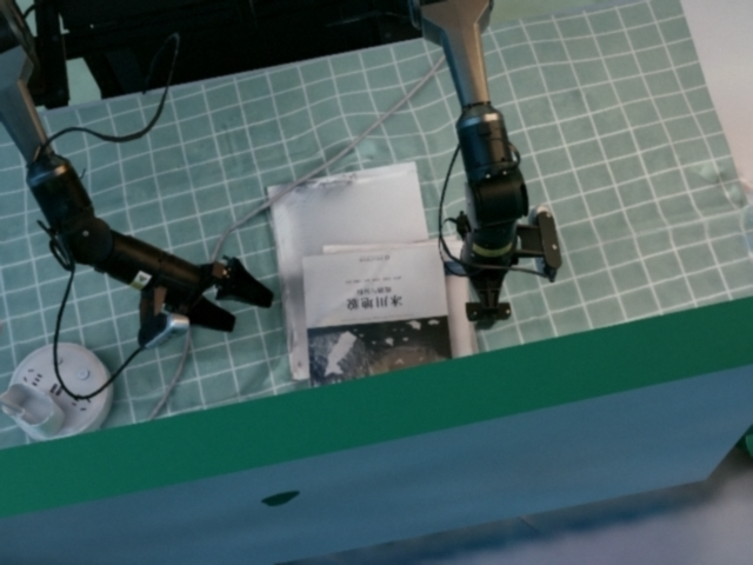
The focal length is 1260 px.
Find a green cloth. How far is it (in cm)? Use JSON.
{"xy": [398, 416], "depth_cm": 101.8}
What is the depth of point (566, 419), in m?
1.162
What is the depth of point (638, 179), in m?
1.737
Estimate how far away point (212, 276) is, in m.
1.513
